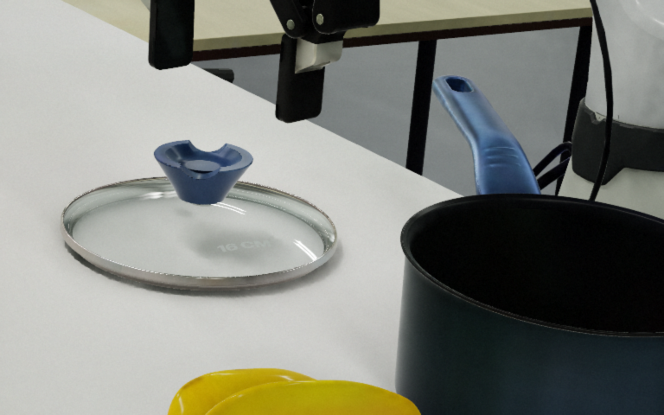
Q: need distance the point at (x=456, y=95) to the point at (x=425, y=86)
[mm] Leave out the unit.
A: 1412
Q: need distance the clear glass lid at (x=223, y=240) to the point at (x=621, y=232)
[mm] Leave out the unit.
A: 233
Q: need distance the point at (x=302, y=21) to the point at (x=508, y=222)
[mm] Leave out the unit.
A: 239
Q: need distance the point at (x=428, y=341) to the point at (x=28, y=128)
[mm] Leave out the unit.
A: 502
